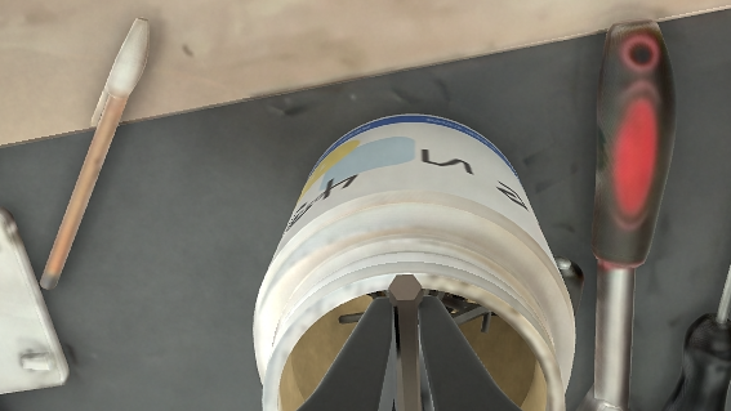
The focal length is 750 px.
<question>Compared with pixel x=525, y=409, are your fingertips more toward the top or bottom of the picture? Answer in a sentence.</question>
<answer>The fingertips are closer to the top edge than pixel x=525, y=409.</answer>
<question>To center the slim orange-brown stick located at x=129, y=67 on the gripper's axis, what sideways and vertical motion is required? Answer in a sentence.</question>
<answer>You'd move 113 millimetres to the left and 38 millimetres down.</answer>
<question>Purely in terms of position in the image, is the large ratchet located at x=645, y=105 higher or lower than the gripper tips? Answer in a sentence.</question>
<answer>In the image, the large ratchet located at x=645, y=105 appears higher than the gripper tips.</answer>
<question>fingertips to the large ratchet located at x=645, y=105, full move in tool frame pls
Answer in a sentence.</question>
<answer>The fingertips will meet the large ratchet located at x=645, y=105 after a gripper-frame move of 99 millimetres to the right, 44 millimetres down and 182 millimetres forward.</answer>
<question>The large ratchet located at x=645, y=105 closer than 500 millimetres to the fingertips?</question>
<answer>yep</answer>
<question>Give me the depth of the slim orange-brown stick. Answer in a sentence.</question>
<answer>I'd estimate 316 millimetres.</answer>
